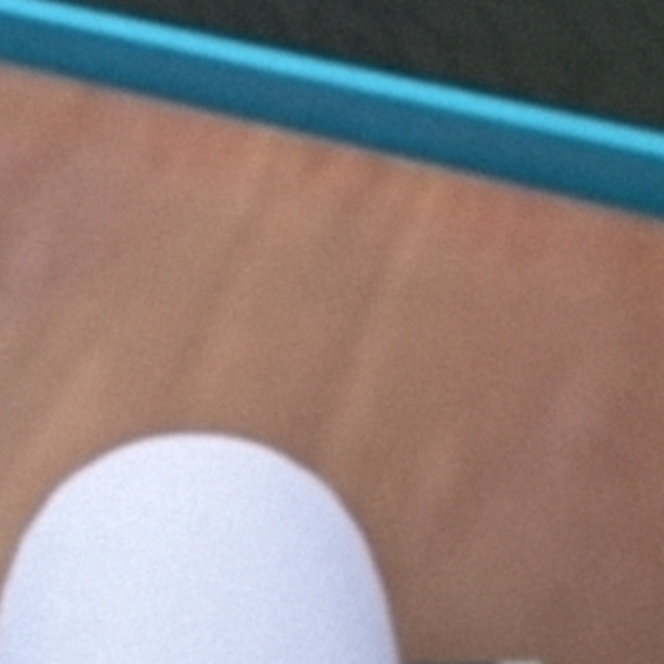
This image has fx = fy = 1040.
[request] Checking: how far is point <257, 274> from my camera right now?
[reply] ~8.2 inches
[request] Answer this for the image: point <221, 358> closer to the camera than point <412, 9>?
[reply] Yes
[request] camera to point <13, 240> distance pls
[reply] ~8.1 inches
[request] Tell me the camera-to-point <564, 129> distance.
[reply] ~8.7 inches
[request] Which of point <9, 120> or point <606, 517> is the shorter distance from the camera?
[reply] Point <606, 517>
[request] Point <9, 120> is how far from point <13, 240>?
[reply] ~1.5 inches
